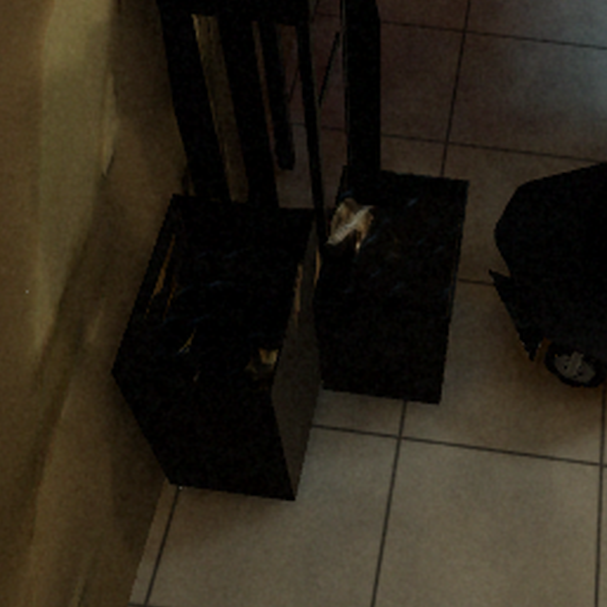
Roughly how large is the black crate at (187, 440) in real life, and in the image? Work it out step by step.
Actual size ≈ 61.8 cm
Edges: (200, 488), (239, 203)
Size in pixels = √((239 - 200)² + (488 - 203)²) = 288 px
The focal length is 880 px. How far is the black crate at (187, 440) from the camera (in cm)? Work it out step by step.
Depth = focal length · actual size / size in pixels = 880 · 61.8 / 288 = 188.8 cm
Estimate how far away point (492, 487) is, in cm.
198.4
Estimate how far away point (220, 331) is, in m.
1.73
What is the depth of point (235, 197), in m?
2.23
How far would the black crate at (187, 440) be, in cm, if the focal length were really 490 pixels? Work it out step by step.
Depth = focal length · actual size / size in pixels = 490 · 61.8 / 288 = 105.1 cm
